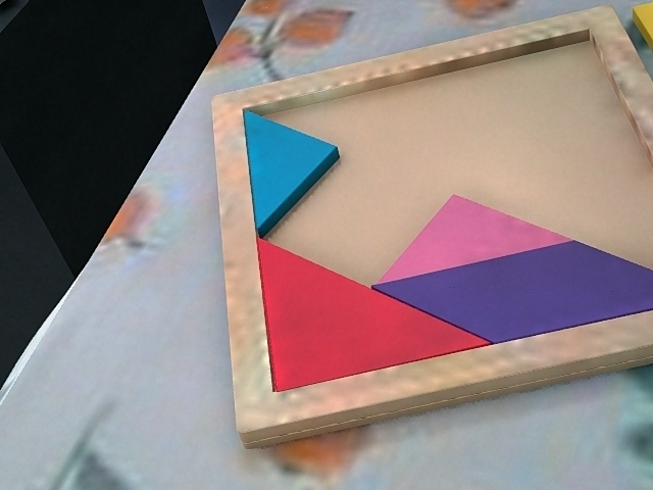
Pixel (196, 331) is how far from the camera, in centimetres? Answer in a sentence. It's about 27.2cm away.
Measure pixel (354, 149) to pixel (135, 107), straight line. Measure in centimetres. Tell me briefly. Looks like 19.5cm.
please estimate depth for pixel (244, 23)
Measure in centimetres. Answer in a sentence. The depth is 35.7cm.
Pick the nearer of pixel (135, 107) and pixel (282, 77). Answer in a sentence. That's pixel (282, 77).
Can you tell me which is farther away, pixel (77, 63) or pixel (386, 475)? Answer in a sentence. Pixel (77, 63) lies farther out.
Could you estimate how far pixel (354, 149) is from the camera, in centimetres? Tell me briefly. Estimated at 30.1cm.
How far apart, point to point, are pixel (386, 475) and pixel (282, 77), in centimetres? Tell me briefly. Straight line: 14.5cm.
